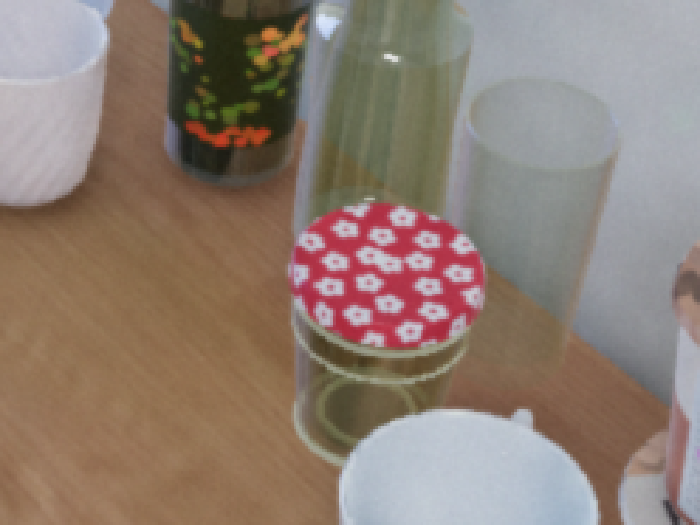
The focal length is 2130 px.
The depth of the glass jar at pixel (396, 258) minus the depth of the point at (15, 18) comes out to -15.1 cm.
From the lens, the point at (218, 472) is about 90.5 cm away.
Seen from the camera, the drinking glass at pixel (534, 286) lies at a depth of 92.4 cm.
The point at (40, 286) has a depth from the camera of 98.5 cm.
